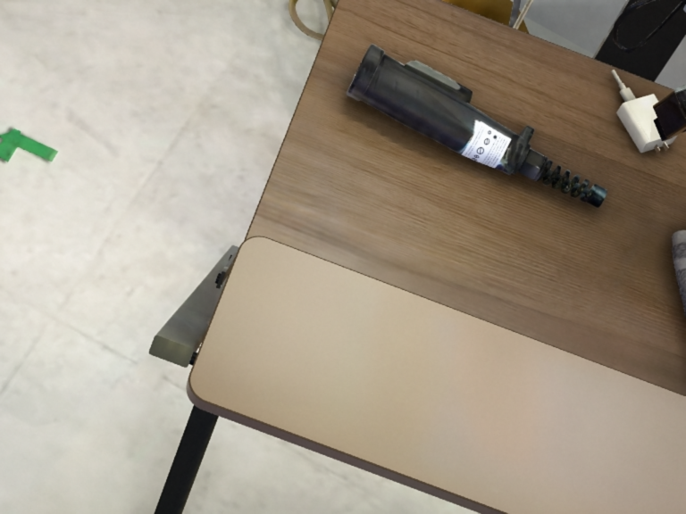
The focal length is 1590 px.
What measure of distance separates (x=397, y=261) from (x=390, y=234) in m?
0.027

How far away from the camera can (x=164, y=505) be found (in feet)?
6.031

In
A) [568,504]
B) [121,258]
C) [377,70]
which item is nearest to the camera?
[568,504]

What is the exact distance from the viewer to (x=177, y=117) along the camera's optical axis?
226.0 centimetres

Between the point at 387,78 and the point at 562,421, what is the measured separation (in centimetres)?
38.7

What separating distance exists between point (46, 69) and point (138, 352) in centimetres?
45.6

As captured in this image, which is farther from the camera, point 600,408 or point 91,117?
point 91,117

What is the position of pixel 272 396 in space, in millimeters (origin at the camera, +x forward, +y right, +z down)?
(1159, -51, 102)

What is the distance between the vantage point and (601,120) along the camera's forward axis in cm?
151.5

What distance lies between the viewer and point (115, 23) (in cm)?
231.4

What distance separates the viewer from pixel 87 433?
200.2cm

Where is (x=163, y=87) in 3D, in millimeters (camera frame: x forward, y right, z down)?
(2278, -258, -243)

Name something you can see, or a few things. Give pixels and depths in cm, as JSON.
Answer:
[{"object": "white power adapter", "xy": [638, 111], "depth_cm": 150.4}, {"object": "black cylindrical handle", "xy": [446, 103], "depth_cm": 143.3}]

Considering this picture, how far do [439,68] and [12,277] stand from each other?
2.654 feet

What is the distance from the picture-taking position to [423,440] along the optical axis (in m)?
1.169

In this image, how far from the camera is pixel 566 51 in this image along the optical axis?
1.546 m

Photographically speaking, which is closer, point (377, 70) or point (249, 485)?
point (377, 70)

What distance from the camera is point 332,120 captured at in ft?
4.743
